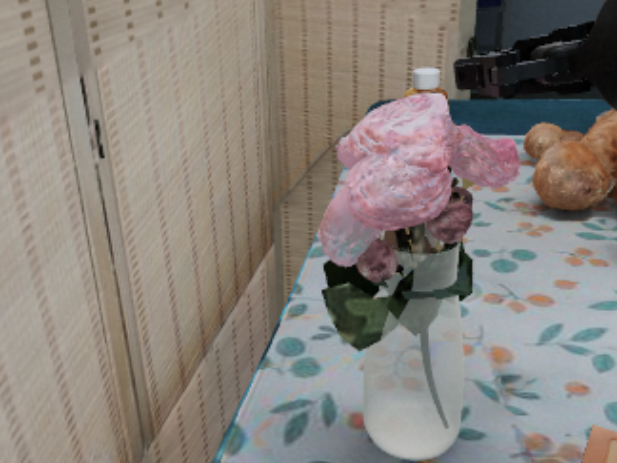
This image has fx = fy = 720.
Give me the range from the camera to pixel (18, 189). 25.5 inches
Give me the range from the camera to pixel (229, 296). 45.7 inches
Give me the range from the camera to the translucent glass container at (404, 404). 22.8 inches
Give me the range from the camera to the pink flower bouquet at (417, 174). 19.0 inches
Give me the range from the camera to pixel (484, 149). 20.4 inches
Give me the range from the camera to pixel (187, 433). 42.0 inches
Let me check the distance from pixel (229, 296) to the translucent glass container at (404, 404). 24.3 inches
